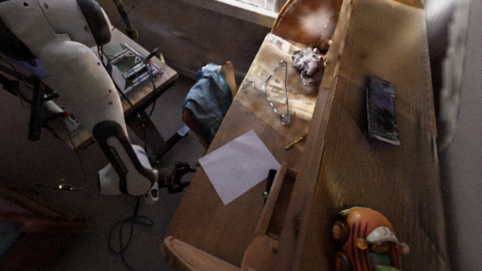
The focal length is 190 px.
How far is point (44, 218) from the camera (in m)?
1.045
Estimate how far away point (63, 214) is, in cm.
121.7
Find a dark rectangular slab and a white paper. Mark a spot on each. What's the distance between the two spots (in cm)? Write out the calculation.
Dark rectangular slab: pixel (377, 115), depth ≈ 41.1 cm
White paper: pixel (236, 174), depth ≈ 78.8 cm
Gap across the image ≈ 36.8 cm
Depth gap = 78.8 − 41.1 = 37.7 cm
Straight-line distance = √(gap across the image² + depth gap²) = √(36.8² + 37.7²) = 52.7 cm
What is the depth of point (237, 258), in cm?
65.6
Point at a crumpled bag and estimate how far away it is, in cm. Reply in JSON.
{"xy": [312, 62], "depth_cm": 98.5}
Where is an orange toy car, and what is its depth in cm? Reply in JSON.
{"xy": [383, 247], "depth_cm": 26.9}
